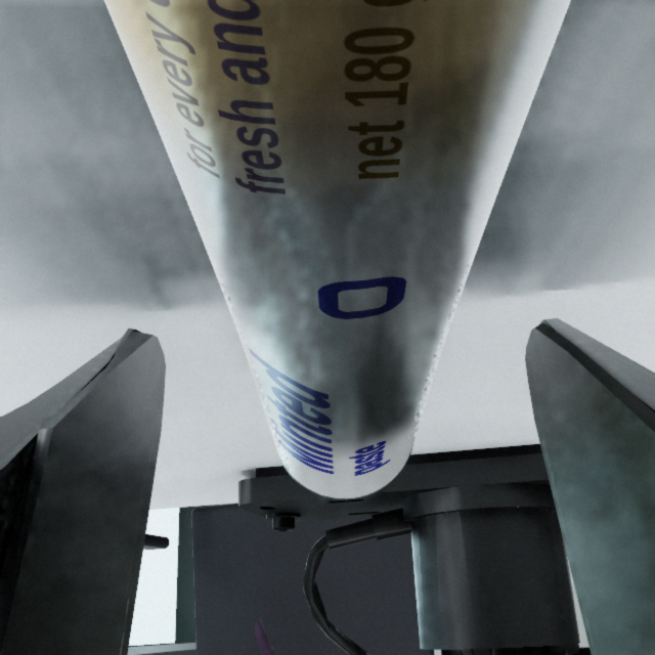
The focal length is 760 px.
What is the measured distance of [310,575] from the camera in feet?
1.07

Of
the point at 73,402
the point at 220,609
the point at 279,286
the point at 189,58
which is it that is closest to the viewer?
the point at 189,58

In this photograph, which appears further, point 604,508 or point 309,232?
point 604,508

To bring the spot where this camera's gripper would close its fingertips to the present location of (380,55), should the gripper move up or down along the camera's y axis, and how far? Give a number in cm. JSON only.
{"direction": "up", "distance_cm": 1.8}

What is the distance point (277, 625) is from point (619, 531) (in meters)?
1.34

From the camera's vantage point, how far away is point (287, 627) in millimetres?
1335

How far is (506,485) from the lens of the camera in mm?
292

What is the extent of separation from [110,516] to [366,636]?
1.27 meters

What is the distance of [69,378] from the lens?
0.12 metres

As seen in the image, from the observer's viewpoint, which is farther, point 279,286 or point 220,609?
point 220,609

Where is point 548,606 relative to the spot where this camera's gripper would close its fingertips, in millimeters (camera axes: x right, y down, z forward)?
(79, 104, 141)

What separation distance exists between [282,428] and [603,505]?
5.8cm

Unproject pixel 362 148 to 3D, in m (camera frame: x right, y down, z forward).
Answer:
(0.003, -0.015, 0.063)

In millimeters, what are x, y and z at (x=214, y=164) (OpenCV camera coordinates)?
(-10, -14, 67)

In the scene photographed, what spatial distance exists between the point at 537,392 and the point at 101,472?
7.9 cm

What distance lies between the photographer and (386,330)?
0.09 metres

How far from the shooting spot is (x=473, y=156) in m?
0.07

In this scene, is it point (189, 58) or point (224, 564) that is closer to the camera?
point (189, 58)

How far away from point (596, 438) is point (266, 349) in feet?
0.16

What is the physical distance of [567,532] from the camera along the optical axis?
0.425ft

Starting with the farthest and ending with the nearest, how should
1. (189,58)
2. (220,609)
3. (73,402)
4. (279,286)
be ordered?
(220,609)
(73,402)
(279,286)
(189,58)

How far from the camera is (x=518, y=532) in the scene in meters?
0.29

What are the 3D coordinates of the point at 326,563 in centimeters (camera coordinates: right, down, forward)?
(-0.1, 41.2, 133.4)

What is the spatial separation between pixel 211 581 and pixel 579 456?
1.38 meters

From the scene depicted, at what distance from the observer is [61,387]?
0.11m

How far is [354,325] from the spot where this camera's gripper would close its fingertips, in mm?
53

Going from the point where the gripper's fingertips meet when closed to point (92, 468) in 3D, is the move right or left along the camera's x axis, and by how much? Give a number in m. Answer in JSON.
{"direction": "left", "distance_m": 0.035}
